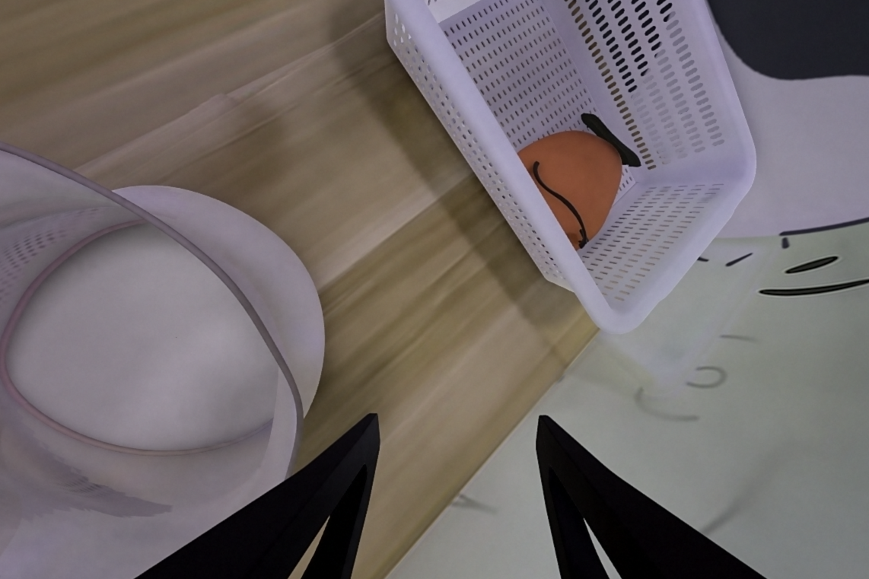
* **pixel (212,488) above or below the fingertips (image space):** below
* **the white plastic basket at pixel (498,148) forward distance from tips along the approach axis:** 13.4 centimetres
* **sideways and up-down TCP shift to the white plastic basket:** 2.5 centimetres to the right; 9.8 centimetres up
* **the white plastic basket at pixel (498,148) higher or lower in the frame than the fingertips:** higher
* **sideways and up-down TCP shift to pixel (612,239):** 16.6 centimetres to the right; 1.6 centimetres up
